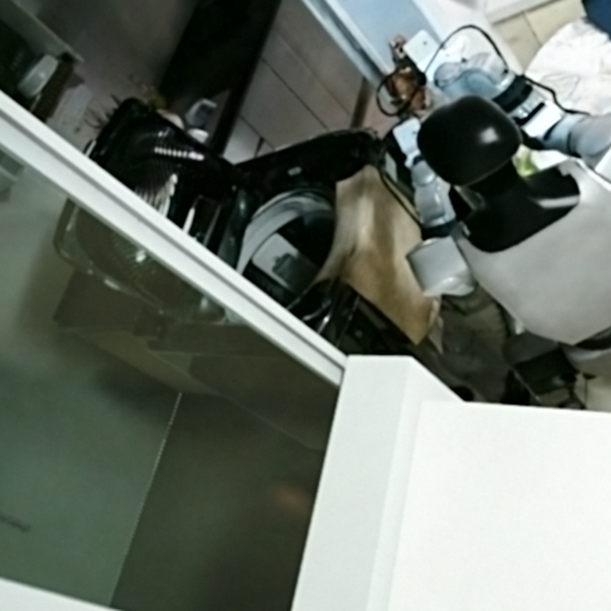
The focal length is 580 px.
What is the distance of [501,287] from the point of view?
0.956 metres

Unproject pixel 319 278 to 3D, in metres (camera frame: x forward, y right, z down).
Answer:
(1.401, 0.006, -0.076)

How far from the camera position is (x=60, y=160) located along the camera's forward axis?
0.732 m

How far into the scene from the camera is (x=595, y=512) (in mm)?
950

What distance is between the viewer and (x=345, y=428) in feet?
3.790

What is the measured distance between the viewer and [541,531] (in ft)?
3.188

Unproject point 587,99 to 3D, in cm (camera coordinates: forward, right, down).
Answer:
(136.8, 55.5, -44.8)

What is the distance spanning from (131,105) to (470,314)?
3.632 ft

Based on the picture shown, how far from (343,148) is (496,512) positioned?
0.935m

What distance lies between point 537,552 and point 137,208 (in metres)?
0.752

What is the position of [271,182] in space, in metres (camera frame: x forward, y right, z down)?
(1.741, -0.129, -0.382)

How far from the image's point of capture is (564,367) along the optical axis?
4.012ft

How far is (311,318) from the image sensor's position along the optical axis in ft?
4.413

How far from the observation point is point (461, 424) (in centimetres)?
110.6

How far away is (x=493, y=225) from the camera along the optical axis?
0.906 m
